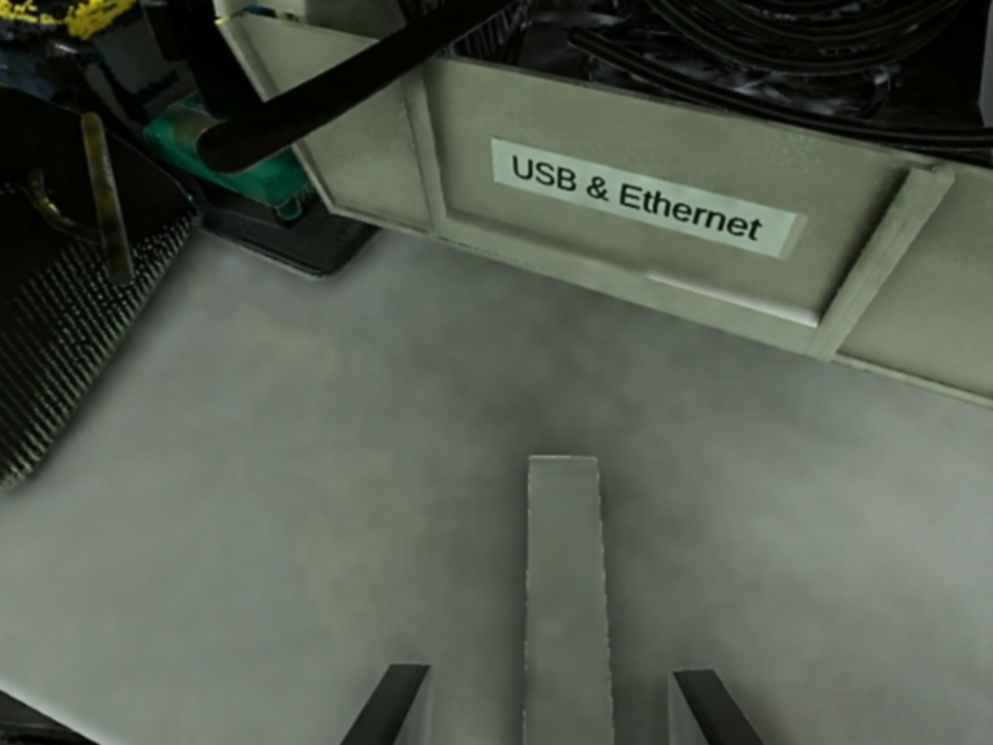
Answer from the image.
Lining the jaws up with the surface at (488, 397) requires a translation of 19 mm to the left and 55 mm up.
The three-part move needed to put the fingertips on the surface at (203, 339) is 114 mm to the left, 74 mm up and 79 mm forward.
